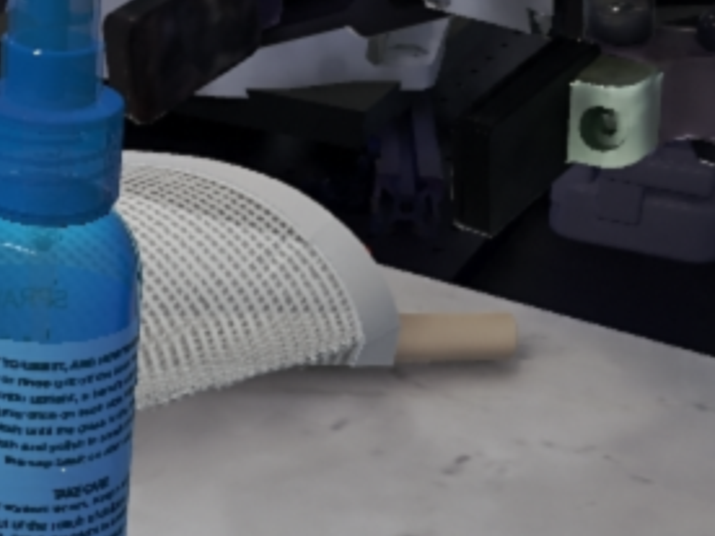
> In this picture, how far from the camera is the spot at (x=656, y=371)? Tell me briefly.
From the lens, the spot at (x=656, y=371) is about 516 mm away.
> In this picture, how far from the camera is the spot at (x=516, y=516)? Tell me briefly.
From the lens, the spot at (x=516, y=516) is about 443 mm away.
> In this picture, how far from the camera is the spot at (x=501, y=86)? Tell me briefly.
From the lens, the spot at (x=501, y=86) is about 370 mm away.
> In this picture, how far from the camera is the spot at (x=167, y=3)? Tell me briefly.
From the lens, the spot at (x=167, y=3) is about 404 mm away.
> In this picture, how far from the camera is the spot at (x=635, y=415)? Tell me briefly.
From the lens, the spot at (x=635, y=415) is about 493 mm away.
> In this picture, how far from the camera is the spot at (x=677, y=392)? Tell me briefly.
From the lens, the spot at (x=677, y=392) is about 506 mm away.
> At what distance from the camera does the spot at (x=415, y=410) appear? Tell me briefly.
From the lens, the spot at (x=415, y=410) is about 484 mm away.
